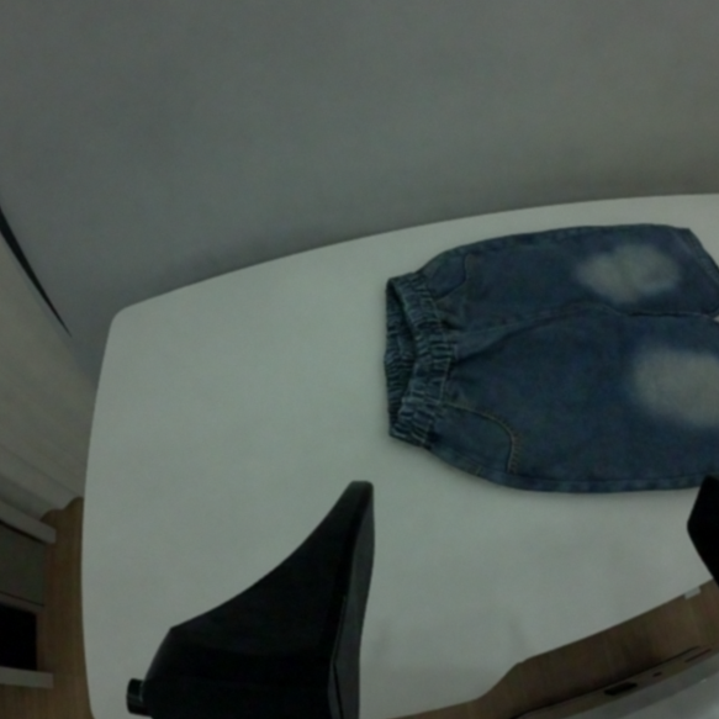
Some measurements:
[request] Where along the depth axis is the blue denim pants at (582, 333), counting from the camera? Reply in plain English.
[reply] From the look of it, the blue denim pants at (582, 333) are 463 millimeters from the camera.
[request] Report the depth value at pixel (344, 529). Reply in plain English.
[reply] Pixel (344, 529) sits 77 millimeters from the camera.
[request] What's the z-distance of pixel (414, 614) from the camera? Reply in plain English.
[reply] The z-distance from the camera to pixel (414, 614) is 349 millimeters.
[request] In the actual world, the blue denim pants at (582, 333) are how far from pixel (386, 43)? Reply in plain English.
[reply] The blue denim pants at (582, 333) and pixel (386, 43) are 429 millimeters apart.
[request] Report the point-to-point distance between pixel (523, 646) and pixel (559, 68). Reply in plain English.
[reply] As the crow flies, pixel (523, 646) to pixel (559, 68) is 724 millimeters.
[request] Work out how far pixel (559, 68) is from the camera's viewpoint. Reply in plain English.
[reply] The estimated depth of pixel (559, 68) from the camera is 521 millimeters.
